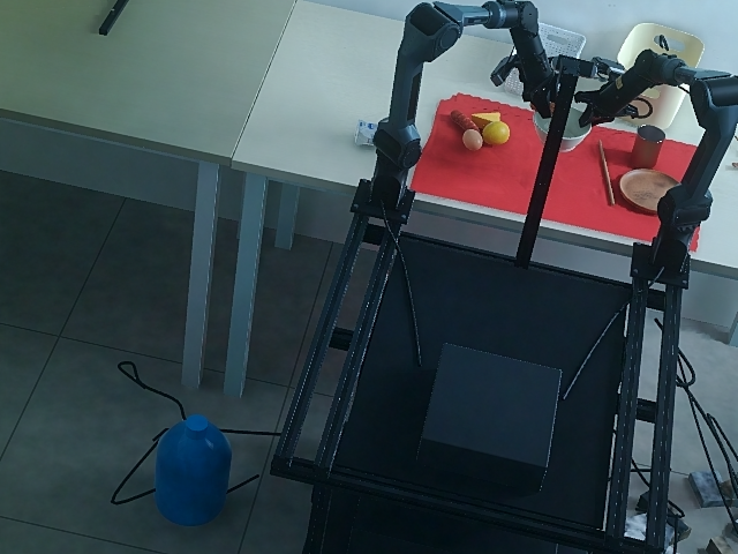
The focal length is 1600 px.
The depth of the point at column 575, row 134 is 3.5 meters.
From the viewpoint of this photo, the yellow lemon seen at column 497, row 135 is 3.6 meters away.
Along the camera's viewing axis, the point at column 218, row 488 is 3.6 meters out.
